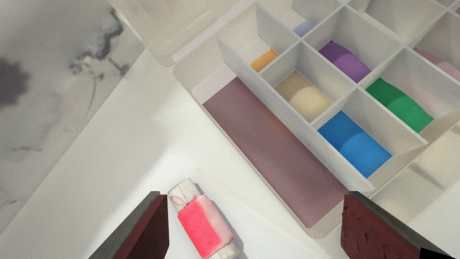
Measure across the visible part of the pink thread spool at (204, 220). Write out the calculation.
True size: about 2.2 cm
Edge pixels: (186, 232), (219, 212)
Apparent size = sqrt((219 - 186)^2 + (232 - 212)^2) = 39 px
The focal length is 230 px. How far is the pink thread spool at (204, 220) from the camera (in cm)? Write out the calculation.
Distance = focal length * true size / apparent size = 230 * 2.2 / 39 = 13.0 cm
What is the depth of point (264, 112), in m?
0.142
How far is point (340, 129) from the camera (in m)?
0.130
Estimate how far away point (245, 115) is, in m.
0.141
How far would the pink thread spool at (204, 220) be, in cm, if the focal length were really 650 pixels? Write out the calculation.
Distance = focal length * true size / apparent size = 650 * 2.2 / 39 = 36.7 cm
